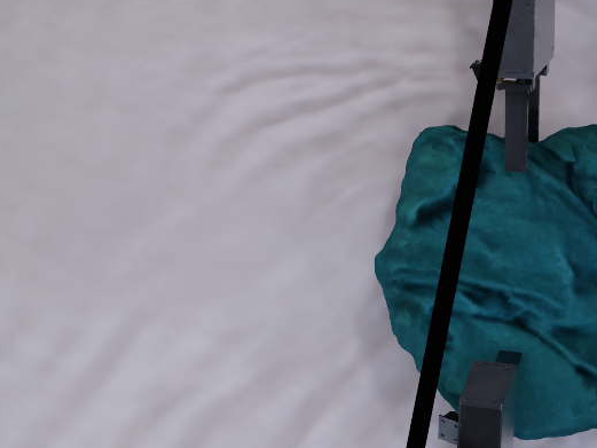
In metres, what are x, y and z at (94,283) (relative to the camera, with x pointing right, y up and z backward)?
(-0.218, -0.064, -4.595)

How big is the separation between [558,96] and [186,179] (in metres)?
0.42

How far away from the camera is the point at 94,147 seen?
4661 mm

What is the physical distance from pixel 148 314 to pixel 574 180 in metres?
0.48

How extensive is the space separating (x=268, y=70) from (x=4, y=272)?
1.214 feet

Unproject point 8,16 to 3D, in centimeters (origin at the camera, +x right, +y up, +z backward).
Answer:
(-31.9, 22.8, -473.2)

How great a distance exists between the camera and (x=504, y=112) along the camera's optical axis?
184.33 inches

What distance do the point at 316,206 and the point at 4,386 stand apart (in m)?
0.39

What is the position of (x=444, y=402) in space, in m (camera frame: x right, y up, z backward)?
(0.153, -0.189, -4.528)

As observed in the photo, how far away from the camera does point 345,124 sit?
4665 millimetres

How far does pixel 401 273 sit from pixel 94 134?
1.390 ft

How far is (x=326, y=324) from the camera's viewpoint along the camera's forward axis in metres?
4.56

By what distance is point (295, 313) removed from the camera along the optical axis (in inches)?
179.75

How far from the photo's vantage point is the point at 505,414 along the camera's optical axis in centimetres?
424.0

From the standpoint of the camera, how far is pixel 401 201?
448.2cm

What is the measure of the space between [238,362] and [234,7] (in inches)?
16.72

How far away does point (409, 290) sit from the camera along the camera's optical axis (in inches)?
174.82

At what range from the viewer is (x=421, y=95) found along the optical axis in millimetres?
4686
